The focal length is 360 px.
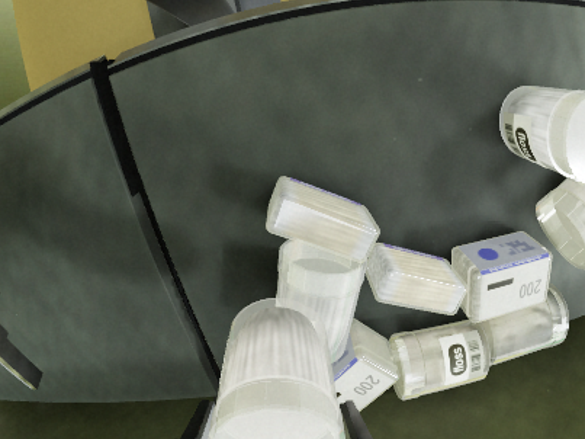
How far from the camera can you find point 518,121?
0.224 metres

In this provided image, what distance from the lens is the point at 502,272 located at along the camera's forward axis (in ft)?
0.797

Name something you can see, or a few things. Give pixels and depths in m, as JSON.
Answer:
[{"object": "clear round tub", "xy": [272, 345], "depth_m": 0.166}]

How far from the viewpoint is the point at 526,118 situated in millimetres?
214

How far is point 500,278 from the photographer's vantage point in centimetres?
24.5

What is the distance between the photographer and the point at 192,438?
0.128 m

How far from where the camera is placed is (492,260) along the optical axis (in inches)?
9.93

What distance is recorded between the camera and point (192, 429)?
135 mm

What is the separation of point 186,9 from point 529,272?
3.227 feet

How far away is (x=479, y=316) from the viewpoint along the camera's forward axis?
25.6cm

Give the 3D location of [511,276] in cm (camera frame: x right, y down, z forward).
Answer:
(17.0, 4.0, 24.4)

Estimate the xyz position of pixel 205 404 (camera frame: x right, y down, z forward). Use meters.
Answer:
(-0.042, 0.090, 0.158)
